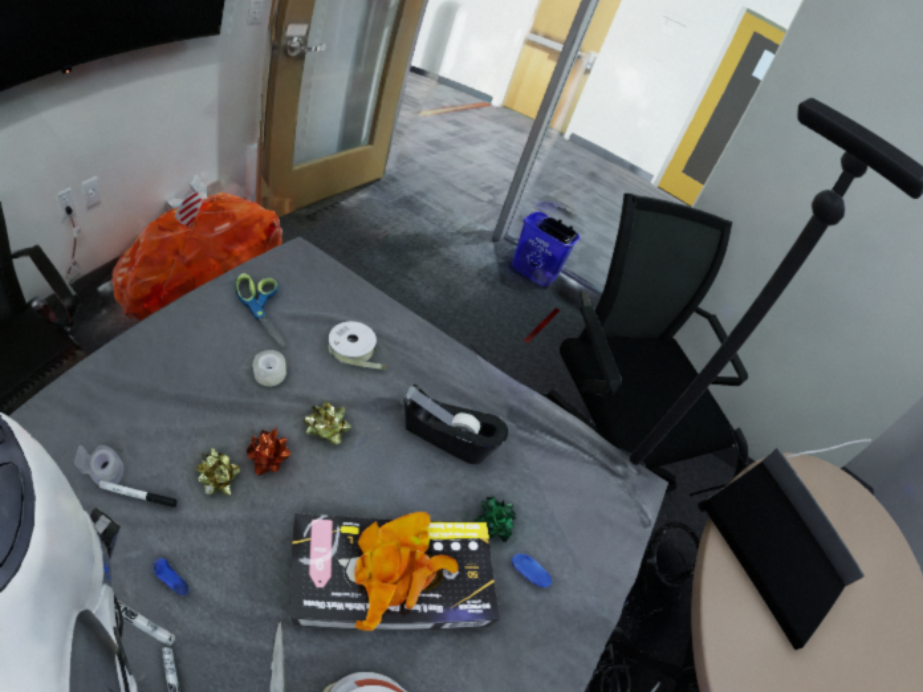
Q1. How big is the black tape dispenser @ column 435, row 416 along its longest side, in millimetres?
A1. 147

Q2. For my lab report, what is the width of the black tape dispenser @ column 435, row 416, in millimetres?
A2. 70

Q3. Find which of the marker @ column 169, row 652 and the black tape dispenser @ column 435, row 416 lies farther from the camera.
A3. black tape dispenser

